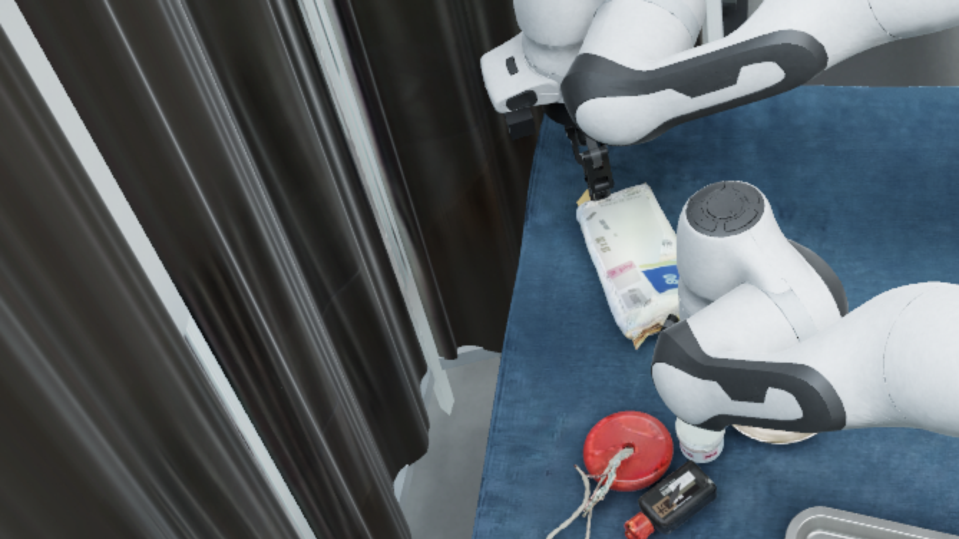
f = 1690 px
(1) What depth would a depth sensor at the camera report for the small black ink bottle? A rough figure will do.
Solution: 1.8 meters or so.
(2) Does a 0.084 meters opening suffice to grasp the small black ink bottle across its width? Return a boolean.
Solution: True
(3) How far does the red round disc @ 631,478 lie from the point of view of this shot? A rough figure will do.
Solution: It's 1.8 meters away.
